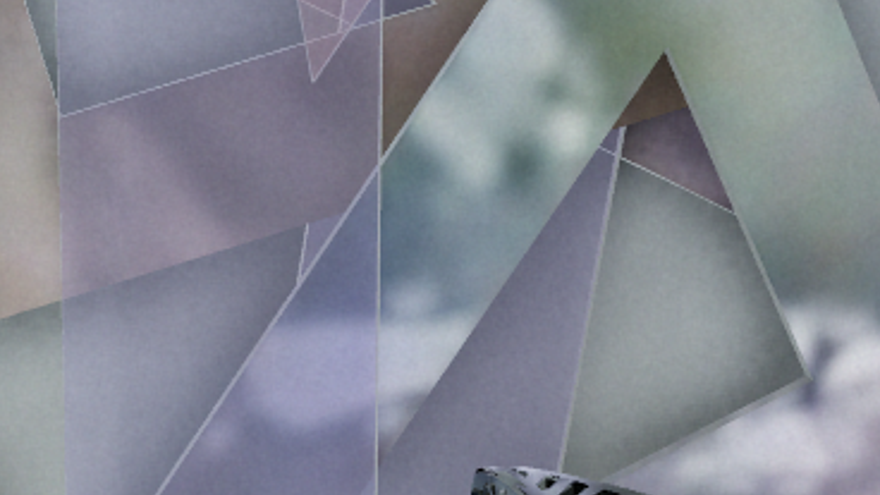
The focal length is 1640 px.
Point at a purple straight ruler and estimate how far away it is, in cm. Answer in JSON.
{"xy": [271, 118], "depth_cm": 14.3}
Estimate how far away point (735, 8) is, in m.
0.147
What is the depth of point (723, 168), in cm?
14.9
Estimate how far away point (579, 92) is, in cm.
14.6
